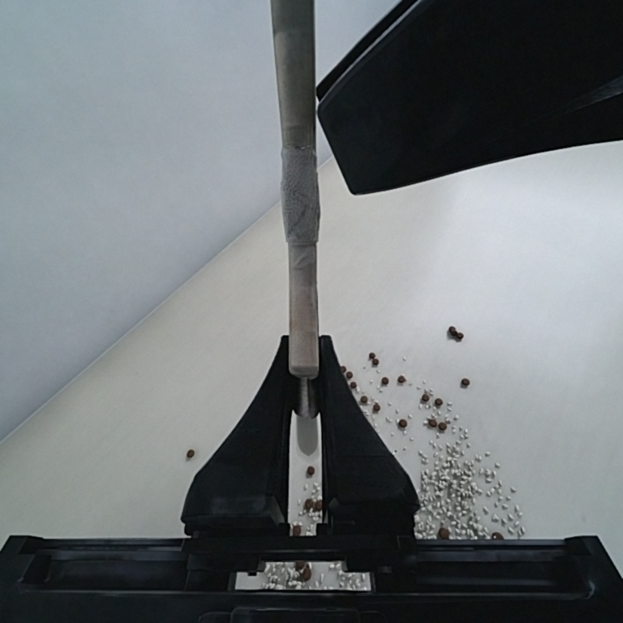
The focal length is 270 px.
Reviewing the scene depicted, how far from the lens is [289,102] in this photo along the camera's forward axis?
0.073 meters

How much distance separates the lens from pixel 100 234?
320 mm

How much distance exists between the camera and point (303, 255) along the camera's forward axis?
0.312 ft

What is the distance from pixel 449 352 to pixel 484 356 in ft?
0.111

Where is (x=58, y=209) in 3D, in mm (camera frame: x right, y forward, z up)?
(-269, 283, 108)

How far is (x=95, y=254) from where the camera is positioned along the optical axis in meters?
0.325

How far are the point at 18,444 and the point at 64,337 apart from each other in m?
0.139

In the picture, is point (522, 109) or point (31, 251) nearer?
point (522, 109)

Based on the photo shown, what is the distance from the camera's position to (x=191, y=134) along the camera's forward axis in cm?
35.0

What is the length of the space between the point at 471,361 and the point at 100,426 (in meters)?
0.435

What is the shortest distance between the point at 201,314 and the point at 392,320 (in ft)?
0.887

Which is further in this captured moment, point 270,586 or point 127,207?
point 127,207

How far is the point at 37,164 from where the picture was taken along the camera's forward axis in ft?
0.845

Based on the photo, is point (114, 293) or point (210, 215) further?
point (210, 215)

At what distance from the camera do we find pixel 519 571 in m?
0.074

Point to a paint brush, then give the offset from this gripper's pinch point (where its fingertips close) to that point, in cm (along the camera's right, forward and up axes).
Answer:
[303,193], offset (0.0, -4.5, 5.6)

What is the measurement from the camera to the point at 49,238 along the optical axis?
286mm

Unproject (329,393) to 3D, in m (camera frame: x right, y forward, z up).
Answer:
(0.007, 0.097, -0.030)
